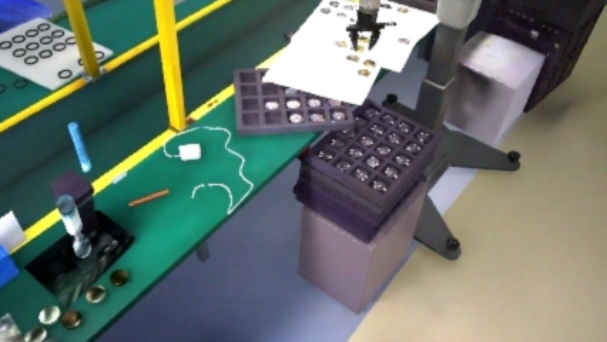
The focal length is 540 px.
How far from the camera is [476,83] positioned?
9.597ft

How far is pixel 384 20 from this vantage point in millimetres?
2373

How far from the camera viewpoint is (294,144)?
6.124 feet

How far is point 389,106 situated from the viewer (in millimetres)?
3222

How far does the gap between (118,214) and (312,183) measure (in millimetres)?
696

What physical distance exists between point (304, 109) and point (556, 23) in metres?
1.799

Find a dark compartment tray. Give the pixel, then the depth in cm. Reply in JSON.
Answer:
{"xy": [369, 205], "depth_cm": 186.6}

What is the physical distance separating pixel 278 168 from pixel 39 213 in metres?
0.743

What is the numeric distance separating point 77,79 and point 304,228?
3.439 feet

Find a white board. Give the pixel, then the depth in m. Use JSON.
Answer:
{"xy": [301, 70], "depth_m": 2.048}

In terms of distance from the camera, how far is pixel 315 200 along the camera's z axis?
2.050m

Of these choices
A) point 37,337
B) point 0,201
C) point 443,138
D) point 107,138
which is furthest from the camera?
point 443,138

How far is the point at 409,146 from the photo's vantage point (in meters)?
2.014

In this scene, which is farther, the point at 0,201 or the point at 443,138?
the point at 443,138

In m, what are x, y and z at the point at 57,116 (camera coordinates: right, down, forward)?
(-0.876, -0.195, 1.928)

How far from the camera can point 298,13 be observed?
2.455 metres

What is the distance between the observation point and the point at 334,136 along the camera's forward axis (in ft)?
6.661

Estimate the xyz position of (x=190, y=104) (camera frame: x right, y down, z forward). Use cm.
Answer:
(-41.7, -24.4, 199.6)
